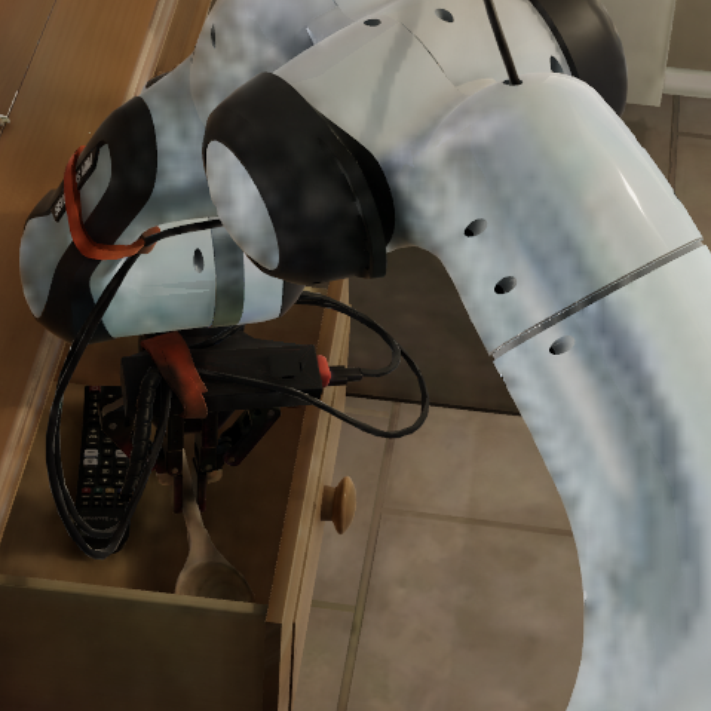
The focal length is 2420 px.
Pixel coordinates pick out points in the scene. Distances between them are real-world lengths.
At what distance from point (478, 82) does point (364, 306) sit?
1859 mm

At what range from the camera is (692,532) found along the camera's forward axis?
103.7 cm

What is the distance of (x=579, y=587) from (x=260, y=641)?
1.080 m

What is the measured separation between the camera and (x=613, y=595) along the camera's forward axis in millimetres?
1052

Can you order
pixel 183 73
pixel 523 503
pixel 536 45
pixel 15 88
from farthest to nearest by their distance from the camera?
pixel 523 503
pixel 15 88
pixel 183 73
pixel 536 45

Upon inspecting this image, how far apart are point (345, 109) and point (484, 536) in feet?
5.336

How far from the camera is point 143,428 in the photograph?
5.205 feet

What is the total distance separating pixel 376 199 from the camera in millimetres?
1117

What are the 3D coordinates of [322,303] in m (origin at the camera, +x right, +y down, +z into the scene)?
(-0.023, -0.037, 1.719)

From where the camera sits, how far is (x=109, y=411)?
172.5cm

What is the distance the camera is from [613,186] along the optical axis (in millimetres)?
1061

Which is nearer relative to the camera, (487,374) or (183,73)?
(183,73)

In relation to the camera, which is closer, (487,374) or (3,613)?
(3,613)

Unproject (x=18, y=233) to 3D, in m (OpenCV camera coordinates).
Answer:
(-0.236, -0.085, 1.695)

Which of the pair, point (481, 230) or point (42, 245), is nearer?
point (481, 230)

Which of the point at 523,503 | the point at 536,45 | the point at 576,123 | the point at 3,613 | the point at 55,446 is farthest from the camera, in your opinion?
the point at 523,503

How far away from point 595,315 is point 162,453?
0.761 m

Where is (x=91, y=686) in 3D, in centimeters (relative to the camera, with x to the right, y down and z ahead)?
(-18.3, 22.9, 167.7)

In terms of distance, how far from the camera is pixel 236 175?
3.717 ft

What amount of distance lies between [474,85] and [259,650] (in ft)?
2.001

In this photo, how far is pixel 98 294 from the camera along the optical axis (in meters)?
1.494

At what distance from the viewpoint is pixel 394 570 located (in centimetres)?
266.5

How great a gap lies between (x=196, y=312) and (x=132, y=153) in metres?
0.200
